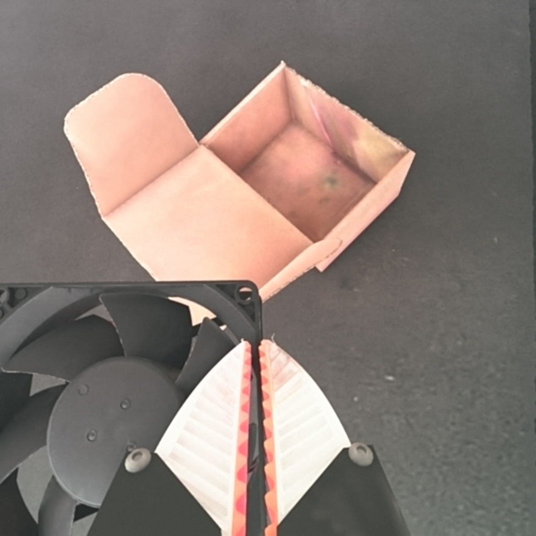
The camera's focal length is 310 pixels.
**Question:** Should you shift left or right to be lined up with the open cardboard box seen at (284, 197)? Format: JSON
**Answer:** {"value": "right"}

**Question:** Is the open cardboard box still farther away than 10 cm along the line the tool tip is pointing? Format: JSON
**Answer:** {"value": true}

